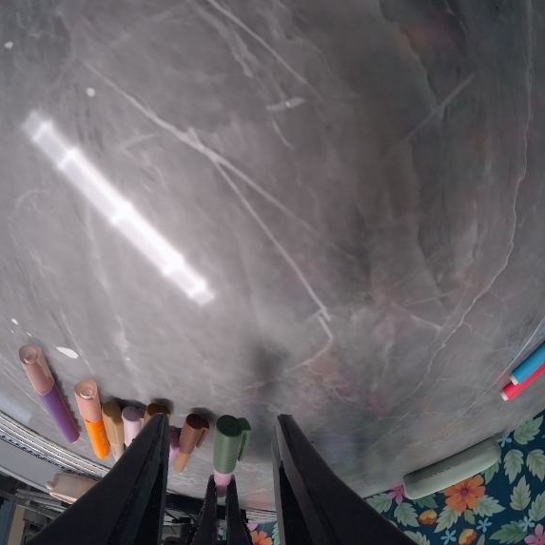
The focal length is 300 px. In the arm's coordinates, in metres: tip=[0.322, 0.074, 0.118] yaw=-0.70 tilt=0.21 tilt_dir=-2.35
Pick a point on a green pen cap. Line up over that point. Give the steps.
Green pen cap: pixel (223, 460)
Going straight down, the gripper lands at: (224, 316)
Error right in the image ≈ 0.002 m
Error up in the image ≈ -0.063 m
Image right, in the arm's axes = (cos(yaw), sin(yaw)) = (cos(-0.70), sin(-0.70)) = (0.765, -0.644)
Image up, in the arm's axes = (-sin(yaw), cos(yaw)) = (0.644, 0.765)
Move = error right × image right + error up × image up = 0.002 × (0.765, -0.644) + (-0.063) × (0.644, 0.765) = (-0.039, -0.049) m
Goal = tip + move = (0.322, 0.074) + (-0.039, -0.049) = (0.283, 0.025) m
Distance to move = √((-0.039)² + (-0.049)²) = 0.063 m
Lined up already (within 0.02 m)? 0.063 ≥ 0.02, so no
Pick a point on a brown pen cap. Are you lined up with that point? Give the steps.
Brown pen cap: pixel (199, 430)
Going straight down, the gripper lands at: (224, 316)
Error right in the image ≈ -0.014 m
Error up in the image ≈ -0.095 m
Image right, in the arm's axes = (cos(yaw), sin(yaw)) = (cos(-0.70), sin(-0.70)) = (0.765, -0.644)
Image up, in the arm's axes = (-sin(yaw), cos(yaw)) = (0.644, 0.765)
Move = error right × image right + error up × image up = -0.014 × (0.765, -0.644) + (-0.095) × (0.644, 0.765) = (-0.072, -0.064) m
Goal = tip + move = (0.322, 0.074) + (-0.072, -0.064) = (0.250, 0.010) m
Distance to move = √((-0.072)² + (-0.064)²) = 0.096 m
Lined up (within 0.02 m)? 0.096 ≥ 0.02, so no
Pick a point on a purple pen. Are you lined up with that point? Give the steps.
Purple pen: pixel (62, 418)
Going straight down, the gripper lands at: (224, 316)
Error right in the image ≈ -0.121 m
Error up in the image ≈ -0.114 m
Image right, in the arm's axes = (cos(yaw), sin(yaw)) = (cos(-0.70), sin(-0.70)) = (0.765, -0.644)
Image up, in the arm's axes = (-sin(yaw), cos(yaw)) = (0.644, 0.765)
Move = error right × image right + error up × image up = -0.121 × (0.765, -0.644) + (-0.114) × (0.644, 0.765) = (-0.166, -0.009) m
Goal = tip + move = (0.322, 0.074) + (-0.166, -0.009) = (0.156, 0.065) m
Distance to move = √((-0.166)² + (-0.009)²) = 0.166 m
Lined up (within 0.02 m)? 0.166 ≥ 0.02, so no
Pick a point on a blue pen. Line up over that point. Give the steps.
Blue pen: pixel (531, 367)
Going straight down, the gripper lands at: (224, 316)
Error right in the image ≈ 0.267 m
Error up in the image ≈ -0.063 m
Image right, in the arm's axes = (cos(yaw), sin(yaw)) = (cos(-0.70), sin(-0.70)) = (0.765, -0.644)
Image up, in the arm's axes = (-sin(yaw), cos(yaw)) = (0.644, 0.765)
Move = error right × image right + error up × image up = 0.267 × (0.765, -0.644) + (-0.063) × (0.644, 0.765) = (0.164, -0.220) m
Goal = tip + move = (0.322, 0.074) + (0.164, -0.220) = (0.486, -0.146) m
Distance to move = √(0.164² + (-0.220)²) = 0.274 m
Lined up already (within 0.02 m)? 0.274 ≥ 0.02, so no
